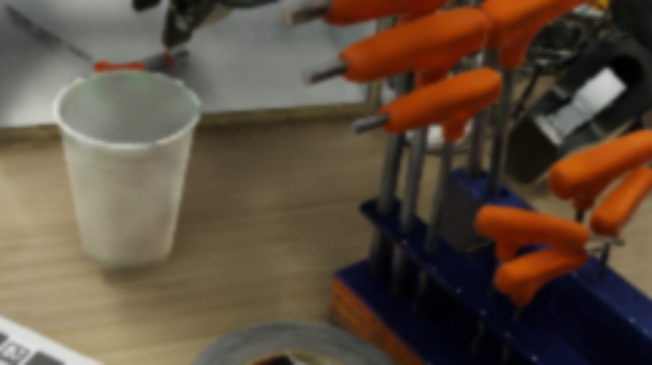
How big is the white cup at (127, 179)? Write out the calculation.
True size ≈ 13.0 cm
Opposite edges: (127, 70), (127, 272)
Size in the image = 272 - 70 = 202 px
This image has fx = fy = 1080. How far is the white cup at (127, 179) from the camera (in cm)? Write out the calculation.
Distance from the camera = focal length * true size / size in the image = 1080 * 13.0 / 202 = 69.5 cm
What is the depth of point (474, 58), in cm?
92.0
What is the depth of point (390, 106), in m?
0.526
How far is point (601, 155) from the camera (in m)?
0.568
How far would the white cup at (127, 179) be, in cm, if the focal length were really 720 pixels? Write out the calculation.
Distance from the camera = focal length * true size / size in the image = 720 * 13.0 / 202 = 46.3 cm
